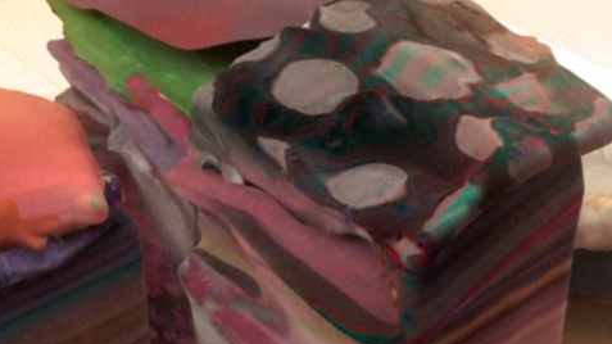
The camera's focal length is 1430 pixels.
<question>Depth estimate for the black polka dot shirt @ (376, 141), please. I need it in m.</question>
<answer>0.850 m</answer>
<question>Tell me the distance between the camera and point (535, 76). I need it in m.</question>
<answer>0.885 m</answer>
<question>Of the two, point (521, 50) and point (388, 336), which one is farther back?</question>
<answer>point (521, 50)</answer>
<question>how far between the black polka dot shirt @ (376, 141) and point (127, 231)
I need it in m.</question>
<answer>0.203 m</answer>
<question>Let me check the distance from point (357, 146) to point (535, 76). I need it in m.</question>
<answer>0.125 m</answer>
<question>Is the distance from the camera to point (331, 179) smaller than the distance from the camera to point (258, 28)?</question>
<answer>yep</answer>
